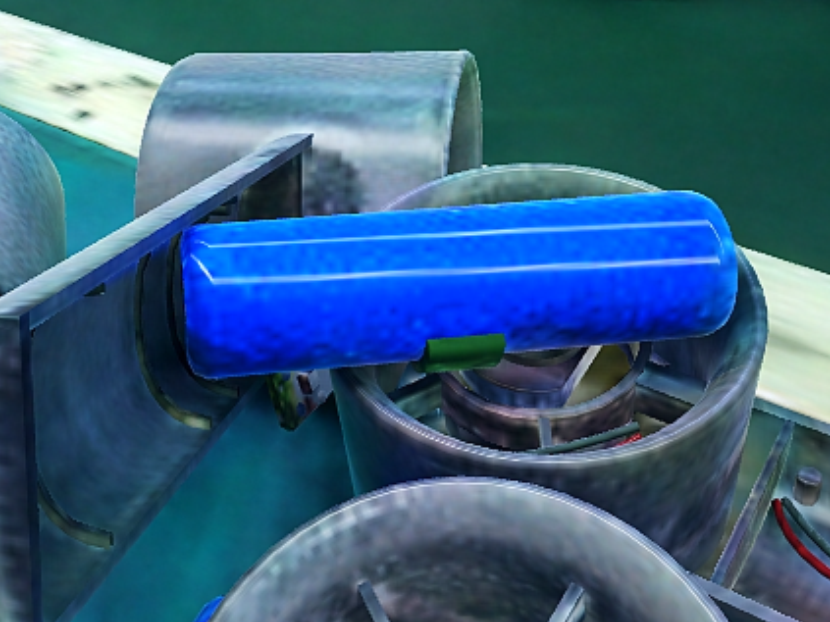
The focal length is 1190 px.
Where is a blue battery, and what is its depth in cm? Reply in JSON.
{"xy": [297, 314], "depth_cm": 13.0}
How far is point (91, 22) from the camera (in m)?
0.34
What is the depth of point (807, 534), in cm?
14.6
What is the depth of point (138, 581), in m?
0.19
